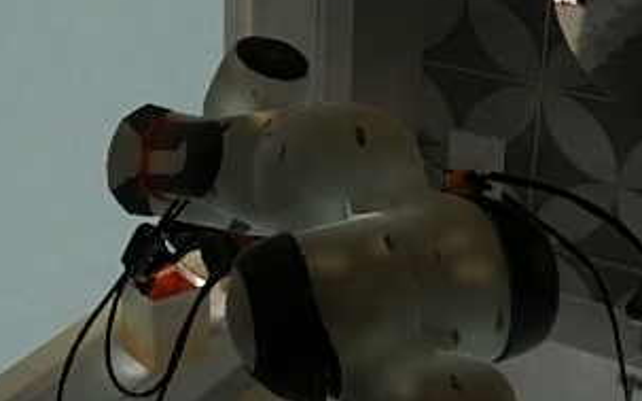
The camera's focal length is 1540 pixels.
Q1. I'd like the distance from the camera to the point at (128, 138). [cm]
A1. 132.2 centimeters.

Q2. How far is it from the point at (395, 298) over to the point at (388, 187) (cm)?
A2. 9.7 centimeters.

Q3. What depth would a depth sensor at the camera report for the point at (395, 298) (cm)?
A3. 96.1 centimeters.

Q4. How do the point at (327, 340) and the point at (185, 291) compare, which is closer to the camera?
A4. The point at (327, 340).

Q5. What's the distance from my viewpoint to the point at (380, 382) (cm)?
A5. 94.3 centimeters.

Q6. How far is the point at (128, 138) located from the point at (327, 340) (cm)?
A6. 43.4 centimeters.

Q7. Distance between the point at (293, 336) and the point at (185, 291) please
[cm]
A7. 69.4 centimeters.

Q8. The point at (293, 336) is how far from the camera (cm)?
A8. 94.8 centimeters.

